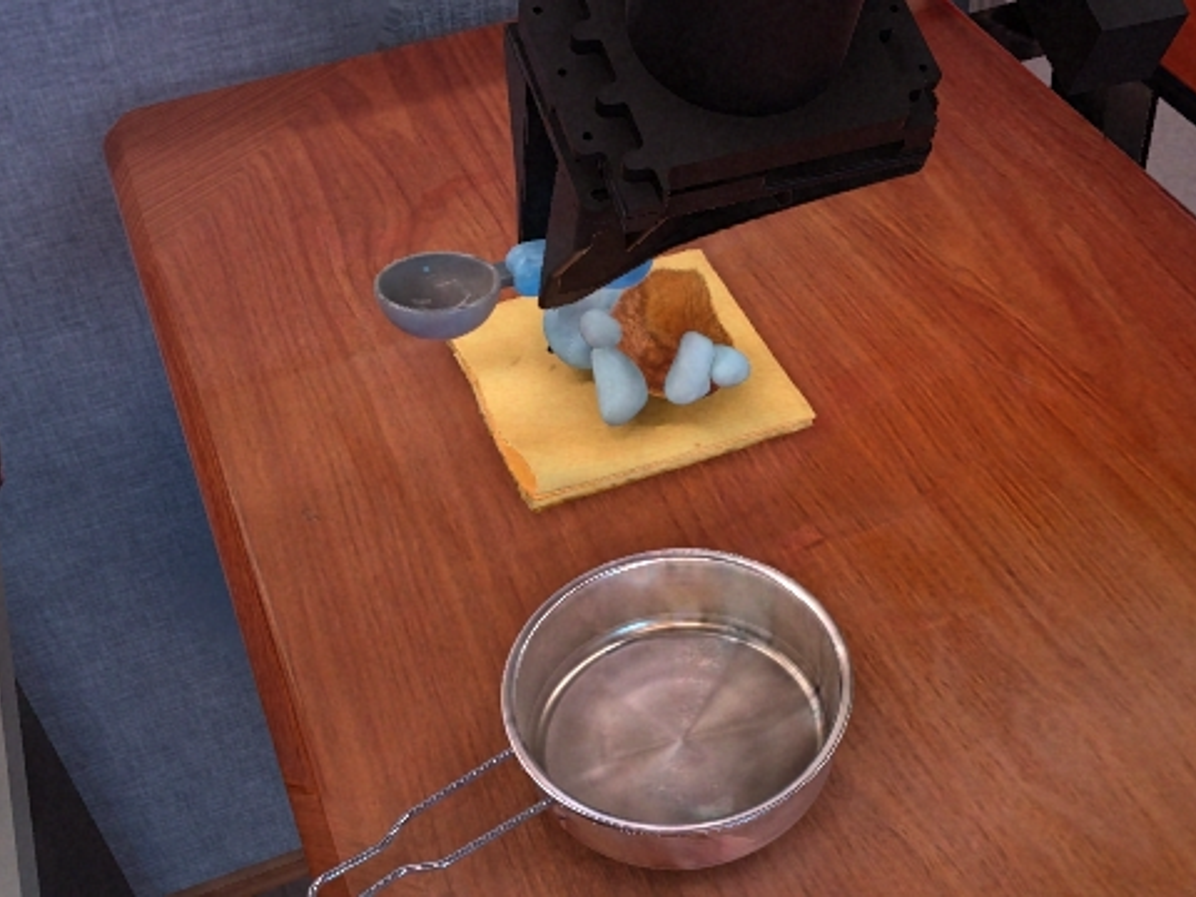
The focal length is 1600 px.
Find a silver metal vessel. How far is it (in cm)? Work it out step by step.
Position in the image: (711, 693)
Endpoints: (563, 585), (585, 844)
Span in the image = √((585 - 563)² + (844 - 585)²) = 260 px
True span ≈ 7.6 cm
Depth = focal length × true span / span in the image = 1600 × 7.6 / 260 = 46.8 cm
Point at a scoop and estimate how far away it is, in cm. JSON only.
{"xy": [442, 305], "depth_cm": 48.0}
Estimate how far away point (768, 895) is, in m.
0.430
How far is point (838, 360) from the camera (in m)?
0.586
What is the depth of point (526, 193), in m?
0.457
